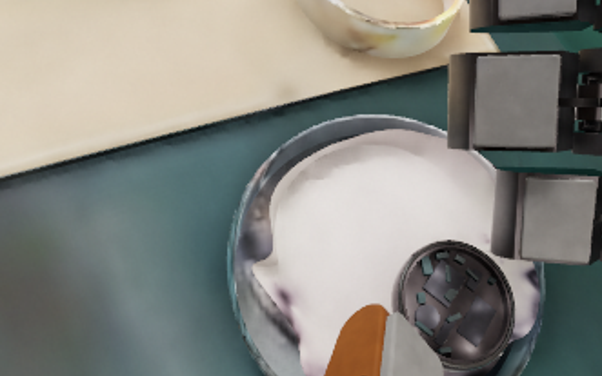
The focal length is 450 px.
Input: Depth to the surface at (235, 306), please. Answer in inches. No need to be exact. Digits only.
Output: 6
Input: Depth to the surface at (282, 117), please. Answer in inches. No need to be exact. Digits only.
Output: 8
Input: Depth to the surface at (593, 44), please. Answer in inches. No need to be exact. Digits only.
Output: 10
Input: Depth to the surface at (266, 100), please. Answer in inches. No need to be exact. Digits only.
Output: 8
